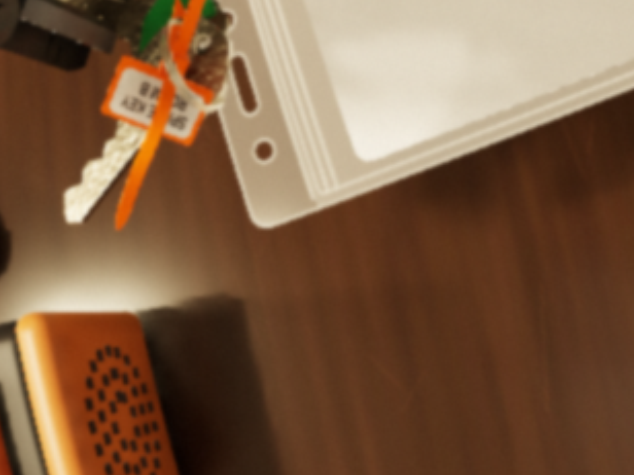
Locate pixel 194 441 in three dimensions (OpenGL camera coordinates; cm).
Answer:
(-4.9, -8.0, -29.9)

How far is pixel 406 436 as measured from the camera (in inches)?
11.24

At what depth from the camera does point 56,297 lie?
31.4 cm

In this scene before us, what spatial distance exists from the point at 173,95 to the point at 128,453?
151mm

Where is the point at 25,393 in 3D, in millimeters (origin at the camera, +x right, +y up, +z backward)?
(-90, -50, -228)

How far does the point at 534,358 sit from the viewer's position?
280mm

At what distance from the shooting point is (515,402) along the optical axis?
280mm

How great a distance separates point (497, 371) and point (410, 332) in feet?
0.116

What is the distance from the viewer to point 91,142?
31.6 centimetres

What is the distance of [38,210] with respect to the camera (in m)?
0.318

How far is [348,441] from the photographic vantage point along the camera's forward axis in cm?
28.9

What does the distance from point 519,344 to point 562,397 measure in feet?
0.086

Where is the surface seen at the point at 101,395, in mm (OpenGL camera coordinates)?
(-72, -53, -250)

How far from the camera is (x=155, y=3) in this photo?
168mm

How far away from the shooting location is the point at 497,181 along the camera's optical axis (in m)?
0.287
